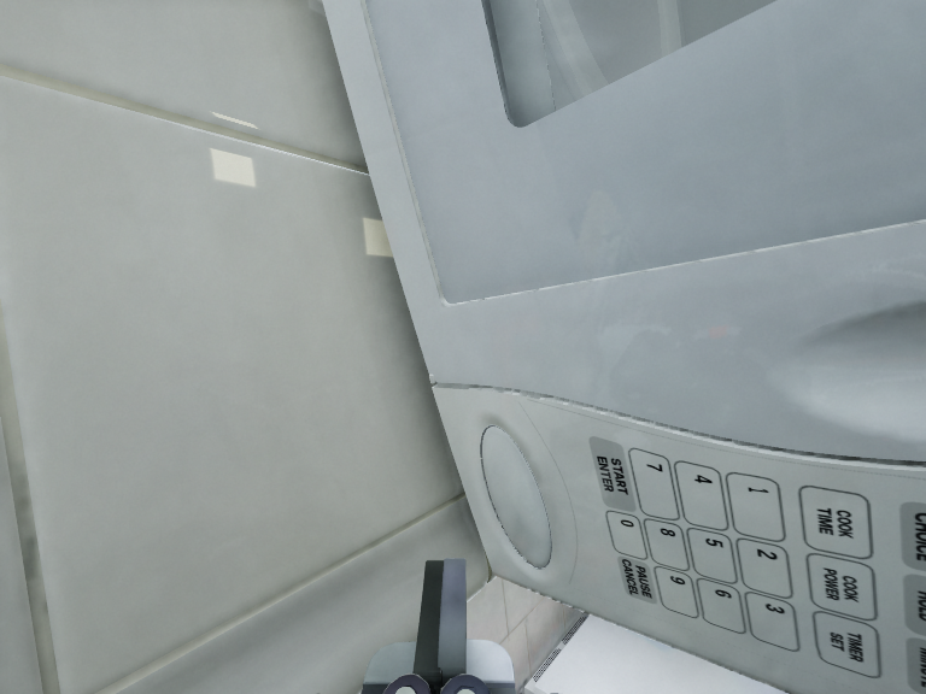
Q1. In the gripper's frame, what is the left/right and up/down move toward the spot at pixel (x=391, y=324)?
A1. 2.5 cm to the left / 7.2 cm up

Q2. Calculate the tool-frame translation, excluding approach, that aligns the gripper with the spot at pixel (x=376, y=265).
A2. 3.1 cm to the left / 9.6 cm up

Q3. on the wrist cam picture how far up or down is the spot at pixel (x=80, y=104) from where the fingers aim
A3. 14.2 cm up

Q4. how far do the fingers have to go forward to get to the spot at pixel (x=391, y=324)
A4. About 6.4 cm

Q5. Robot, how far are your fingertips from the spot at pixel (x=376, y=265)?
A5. About 12.1 cm

